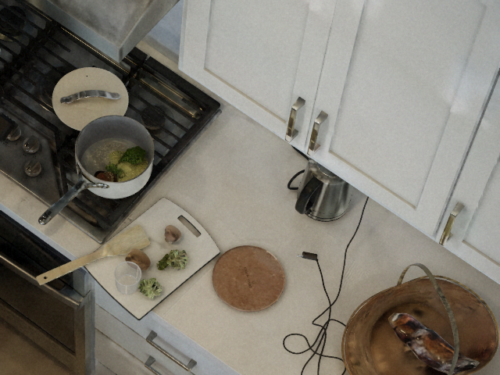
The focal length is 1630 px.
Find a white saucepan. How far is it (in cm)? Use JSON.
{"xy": [96, 144], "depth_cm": 424.5}
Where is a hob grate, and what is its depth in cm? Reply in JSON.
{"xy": [32, 52], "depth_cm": 438.1}
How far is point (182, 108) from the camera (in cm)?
440.8
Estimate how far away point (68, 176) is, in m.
4.279
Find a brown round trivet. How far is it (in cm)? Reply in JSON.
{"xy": [251, 273], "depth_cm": 415.8}
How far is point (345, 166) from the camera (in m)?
3.669
